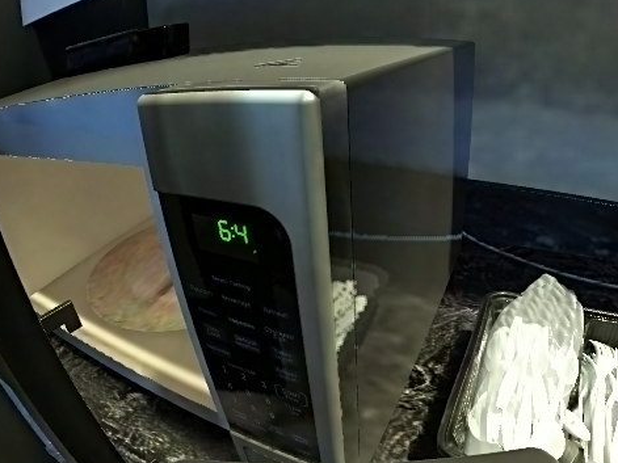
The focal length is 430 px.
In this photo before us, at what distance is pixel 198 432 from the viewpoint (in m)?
0.412

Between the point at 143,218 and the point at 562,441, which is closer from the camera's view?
the point at 562,441

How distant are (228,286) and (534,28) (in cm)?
59.5

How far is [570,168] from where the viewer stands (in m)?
0.603

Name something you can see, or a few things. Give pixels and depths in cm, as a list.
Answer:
- dark elongated box [93,51]: 53.0 cm

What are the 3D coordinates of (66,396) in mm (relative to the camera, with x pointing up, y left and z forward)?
(-86, 132, 193)

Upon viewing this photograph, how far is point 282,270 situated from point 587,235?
635 mm

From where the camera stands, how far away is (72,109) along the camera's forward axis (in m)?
0.279

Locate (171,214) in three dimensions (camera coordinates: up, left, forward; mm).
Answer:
(9, 75, 224)

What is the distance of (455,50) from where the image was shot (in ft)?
1.265

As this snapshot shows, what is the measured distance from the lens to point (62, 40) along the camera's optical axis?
64.9 centimetres

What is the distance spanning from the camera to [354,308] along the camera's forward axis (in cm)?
23.3

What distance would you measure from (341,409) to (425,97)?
22.7 cm

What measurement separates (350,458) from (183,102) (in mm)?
261

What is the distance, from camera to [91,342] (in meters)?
0.479

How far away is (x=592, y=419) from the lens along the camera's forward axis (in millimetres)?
326

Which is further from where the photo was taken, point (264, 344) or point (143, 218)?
point (143, 218)

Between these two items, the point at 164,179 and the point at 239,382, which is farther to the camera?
the point at 239,382
